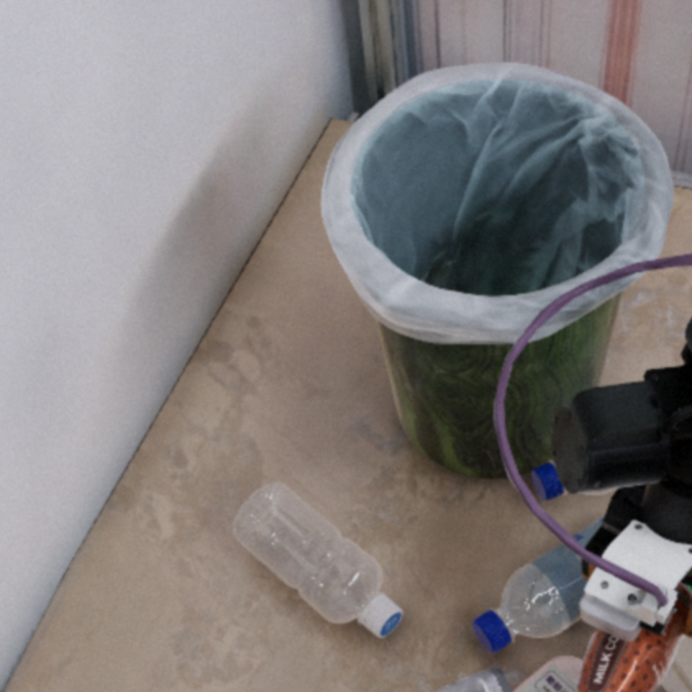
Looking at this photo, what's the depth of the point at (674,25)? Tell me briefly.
Close to 1.243m.
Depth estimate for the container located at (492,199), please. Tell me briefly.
Looks like 1.086m.
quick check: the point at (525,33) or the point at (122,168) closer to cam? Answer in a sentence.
It looks like the point at (122,168) is nearer.
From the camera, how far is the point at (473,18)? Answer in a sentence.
Its depth is about 1.331m.
